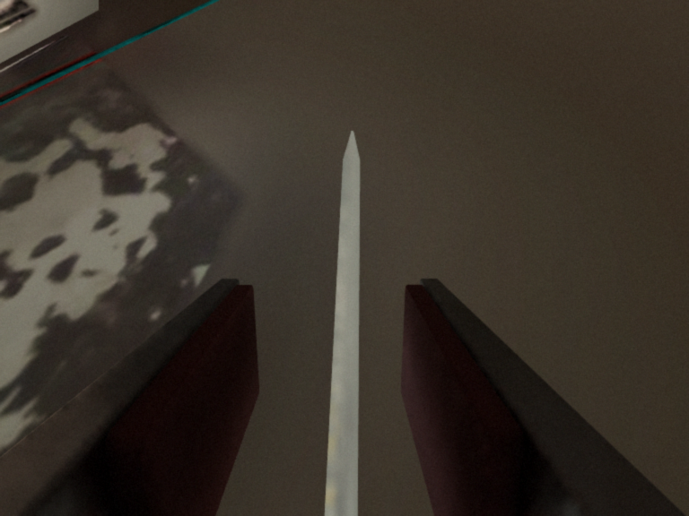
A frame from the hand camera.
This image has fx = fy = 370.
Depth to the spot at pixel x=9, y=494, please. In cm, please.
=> Roughly 2.4 cm
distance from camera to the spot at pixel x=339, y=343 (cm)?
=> Roughly 8.7 cm
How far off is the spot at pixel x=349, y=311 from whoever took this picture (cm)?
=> Roughly 9.2 cm
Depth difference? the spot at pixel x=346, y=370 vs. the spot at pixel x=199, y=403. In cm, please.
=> Roughly 3.9 cm
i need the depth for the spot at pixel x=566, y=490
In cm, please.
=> Roughly 2.5 cm
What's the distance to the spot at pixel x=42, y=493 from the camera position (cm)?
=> Roughly 2.5 cm
